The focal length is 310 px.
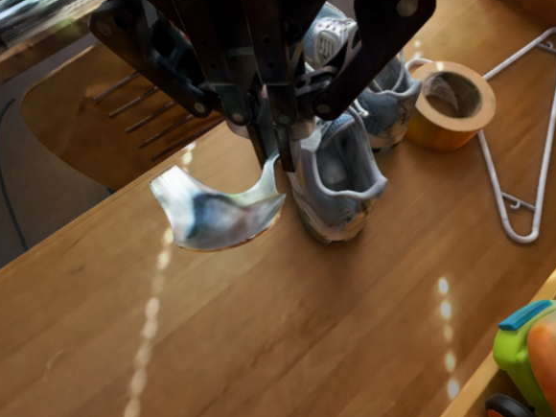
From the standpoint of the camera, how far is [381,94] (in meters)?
0.356

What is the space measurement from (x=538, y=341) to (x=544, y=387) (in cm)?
2.2

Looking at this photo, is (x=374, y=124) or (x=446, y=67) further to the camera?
(x=446, y=67)

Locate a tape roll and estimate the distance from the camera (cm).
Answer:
(467, 101), 44.8 cm

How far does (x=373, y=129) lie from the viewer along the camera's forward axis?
0.395 m

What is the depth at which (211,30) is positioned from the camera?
10.8 cm

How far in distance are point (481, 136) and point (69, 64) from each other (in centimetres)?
57.5

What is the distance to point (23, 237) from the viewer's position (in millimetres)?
1076

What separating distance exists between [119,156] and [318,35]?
384 millimetres

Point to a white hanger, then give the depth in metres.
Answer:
(519, 240), 0.398 metres

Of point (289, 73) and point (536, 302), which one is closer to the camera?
point (289, 73)

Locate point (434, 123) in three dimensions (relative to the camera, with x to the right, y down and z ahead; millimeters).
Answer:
(200, -108, 403)

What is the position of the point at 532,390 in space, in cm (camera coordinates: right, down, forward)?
(14.1, 10.1, 17.5)

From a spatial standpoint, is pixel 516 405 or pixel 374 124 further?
pixel 374 124

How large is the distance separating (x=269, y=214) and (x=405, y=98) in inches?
11.63

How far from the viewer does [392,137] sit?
40.4cm

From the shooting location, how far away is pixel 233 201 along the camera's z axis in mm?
147

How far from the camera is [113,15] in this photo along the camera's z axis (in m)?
0.116

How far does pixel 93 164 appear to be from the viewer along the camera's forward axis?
20.41 inches
